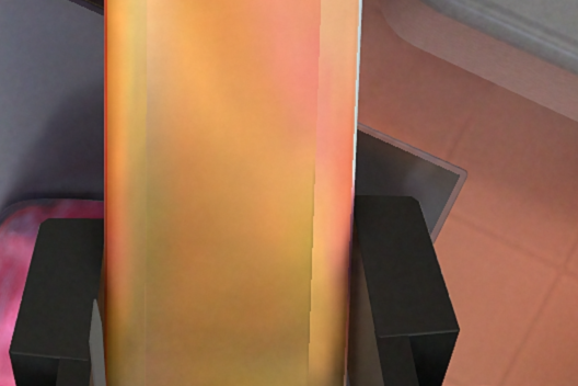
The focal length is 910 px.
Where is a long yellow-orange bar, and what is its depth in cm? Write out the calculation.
Position in the image: (250, 126)
Edge pixels: (104, 160), (355, 160)
Apparent size = 355 - 104 = 251 px
True size: about 2.6 cm
Distance = focal length * true size / apparent size = 910 * 2.6 / 251 = 9.4 cm
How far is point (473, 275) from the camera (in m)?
0.91
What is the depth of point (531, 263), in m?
0.90
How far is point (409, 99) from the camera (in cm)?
91.2
